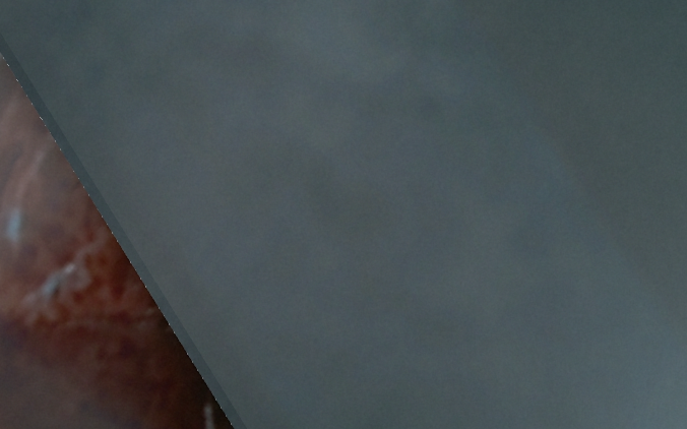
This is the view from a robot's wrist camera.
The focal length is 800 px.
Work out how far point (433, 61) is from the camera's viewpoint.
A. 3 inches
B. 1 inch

A

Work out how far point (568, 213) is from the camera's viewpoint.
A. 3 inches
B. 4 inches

A

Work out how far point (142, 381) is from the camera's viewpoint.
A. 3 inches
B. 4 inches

B

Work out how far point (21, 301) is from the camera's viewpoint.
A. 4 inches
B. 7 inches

A

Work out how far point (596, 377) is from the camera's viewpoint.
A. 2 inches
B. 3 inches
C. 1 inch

B

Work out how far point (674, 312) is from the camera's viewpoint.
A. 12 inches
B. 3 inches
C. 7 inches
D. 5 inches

B

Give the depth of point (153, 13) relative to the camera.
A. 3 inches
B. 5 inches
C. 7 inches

A

